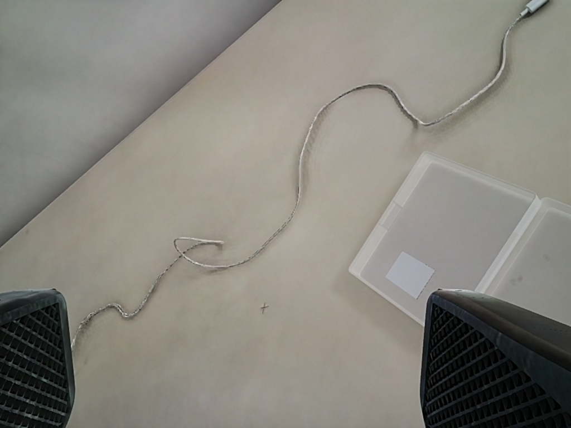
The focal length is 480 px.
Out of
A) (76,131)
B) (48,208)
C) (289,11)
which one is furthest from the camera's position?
(48,208)

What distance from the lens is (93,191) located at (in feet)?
2.489

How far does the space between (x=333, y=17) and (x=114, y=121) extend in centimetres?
38.3

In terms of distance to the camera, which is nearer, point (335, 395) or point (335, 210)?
point (335, 395)

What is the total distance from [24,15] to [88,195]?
0.285m

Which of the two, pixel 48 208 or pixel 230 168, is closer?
pixel 230 168

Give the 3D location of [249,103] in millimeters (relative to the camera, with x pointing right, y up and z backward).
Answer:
(-42, 130, -562)

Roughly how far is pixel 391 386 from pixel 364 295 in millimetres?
69

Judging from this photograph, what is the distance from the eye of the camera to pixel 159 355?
0.498 meters

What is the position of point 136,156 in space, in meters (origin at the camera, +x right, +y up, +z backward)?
(-0.221, 0.085, -0.705)

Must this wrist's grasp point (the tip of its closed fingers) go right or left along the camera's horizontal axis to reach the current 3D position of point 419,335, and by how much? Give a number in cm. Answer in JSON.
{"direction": "right", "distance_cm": 9.7}

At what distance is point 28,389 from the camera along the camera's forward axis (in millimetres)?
66

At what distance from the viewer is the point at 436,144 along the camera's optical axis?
37.1 cm

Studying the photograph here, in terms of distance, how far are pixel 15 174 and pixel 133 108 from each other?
0.253m

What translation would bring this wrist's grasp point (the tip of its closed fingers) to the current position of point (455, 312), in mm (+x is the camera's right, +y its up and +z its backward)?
(29, 8, 15)

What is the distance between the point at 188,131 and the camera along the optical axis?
0.633 meters

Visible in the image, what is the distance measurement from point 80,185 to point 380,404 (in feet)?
2.159

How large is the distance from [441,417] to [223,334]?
1.303 feet

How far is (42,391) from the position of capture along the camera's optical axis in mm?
69

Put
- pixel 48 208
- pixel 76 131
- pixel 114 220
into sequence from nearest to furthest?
pixel 114 220 → pixel 76 131 → pixel 48 208

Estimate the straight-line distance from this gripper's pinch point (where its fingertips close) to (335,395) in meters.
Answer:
0.295

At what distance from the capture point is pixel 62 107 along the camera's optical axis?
69.2 centimetres

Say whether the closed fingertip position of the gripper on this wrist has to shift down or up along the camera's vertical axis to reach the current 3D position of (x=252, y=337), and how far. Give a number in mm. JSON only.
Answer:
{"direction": "down", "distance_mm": 88}

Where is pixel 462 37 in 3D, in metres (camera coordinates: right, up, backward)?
(0.146, 0.146, -0.393)

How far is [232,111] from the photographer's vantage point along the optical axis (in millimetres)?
580

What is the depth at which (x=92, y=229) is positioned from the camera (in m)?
0.712

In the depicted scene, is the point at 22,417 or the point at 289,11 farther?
the point at 289,11
